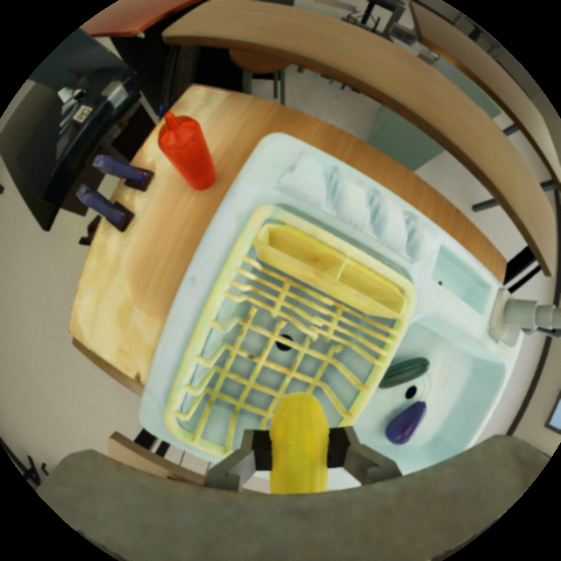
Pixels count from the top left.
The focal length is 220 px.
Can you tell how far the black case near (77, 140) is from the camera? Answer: 0.239 meters.
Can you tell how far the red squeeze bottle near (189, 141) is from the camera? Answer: 0.129 meters.
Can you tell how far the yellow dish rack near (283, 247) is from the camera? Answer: 0.159 meters.
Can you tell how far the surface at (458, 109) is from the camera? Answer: 0.139 meters.
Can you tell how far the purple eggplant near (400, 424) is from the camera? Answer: 0.181 meters.
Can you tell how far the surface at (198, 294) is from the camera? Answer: 0.133 meters.
